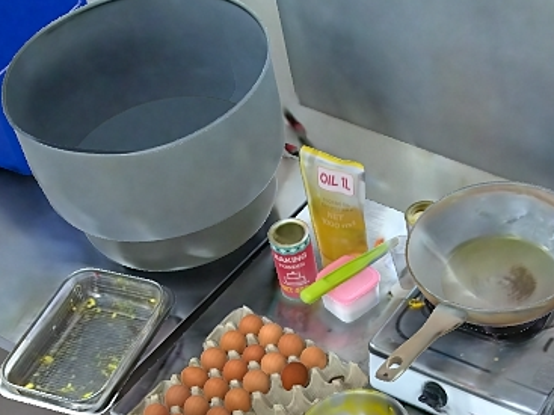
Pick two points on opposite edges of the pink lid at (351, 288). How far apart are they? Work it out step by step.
True span ≈ 9.9 cm
Opposite edges: (333, 301), (378, 272)
Span in pixels = √((378 − 333)² + (301 − 272)²) = 54 px
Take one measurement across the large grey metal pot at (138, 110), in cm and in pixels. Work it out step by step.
True span ≈ 45.1 cm
Opposite edges: (24, 152), (281, 108)
Span in pixels = √((281 − 24)² + (152 − 108)²) = 261 px
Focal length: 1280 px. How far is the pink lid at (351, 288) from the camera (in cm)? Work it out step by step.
Depth = focal length × true span / span in pixels = 1280 × 9.9 / 54 = 234.7 cm
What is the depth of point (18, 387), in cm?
218.6
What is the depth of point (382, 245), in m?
2.309
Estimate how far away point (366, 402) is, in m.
2.101
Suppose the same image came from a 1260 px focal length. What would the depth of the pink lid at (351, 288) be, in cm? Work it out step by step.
Depth = focal length × true span / span in pixels = 1260 × 9.9 / 54 = 231.0 cm
